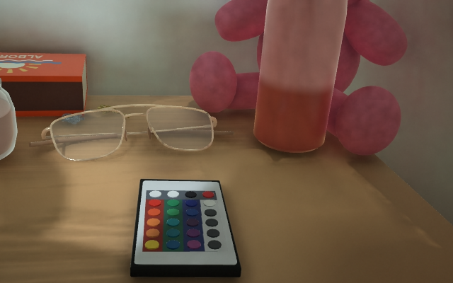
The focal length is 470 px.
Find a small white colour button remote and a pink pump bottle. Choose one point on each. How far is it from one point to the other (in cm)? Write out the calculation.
Small white colour button remote: at (165, 225), depth ≈ 27.1 cm
Pink pump bottle: at (288, 40), depth ≈ 35.1 cm
Gap in the image plane ≈ 14.8 cm
Depth gap = 35.1 − 27.1 = 8.0 cm
Distance = √(gap in the image plane² + depth gap²) = √(14.8² + 8.0²) = 16.8 cm
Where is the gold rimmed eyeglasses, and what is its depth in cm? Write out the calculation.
Pixel: (187, 126)
Edges: (41, 138), (217, 122)
Size in pixels = √((217 − 41)² + (138 − 122)²) = 177 px
Actual size ≈ 14.1 cm
Distance = focal length × actual size ÷ size in pixels = 470 × 14.1 ÷ 177 = 37.4 cm
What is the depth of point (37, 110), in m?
0.416
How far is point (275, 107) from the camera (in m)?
0.375
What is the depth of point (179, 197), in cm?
30.0
